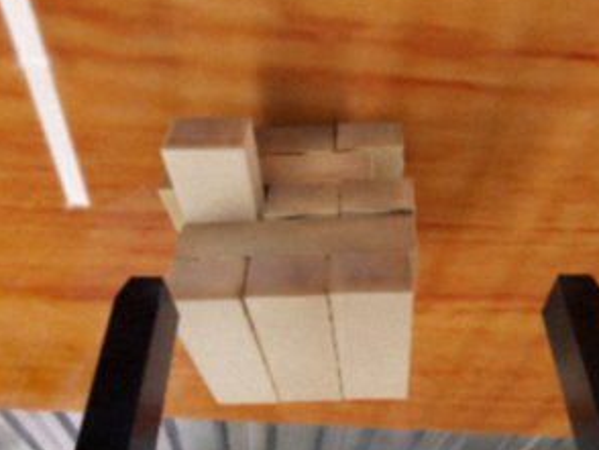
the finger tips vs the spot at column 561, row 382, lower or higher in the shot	higher
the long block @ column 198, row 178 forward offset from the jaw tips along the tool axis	4.7 centimetres
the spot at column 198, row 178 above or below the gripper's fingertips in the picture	above
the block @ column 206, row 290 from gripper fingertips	5.7 centimetres
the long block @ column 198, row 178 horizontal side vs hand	left
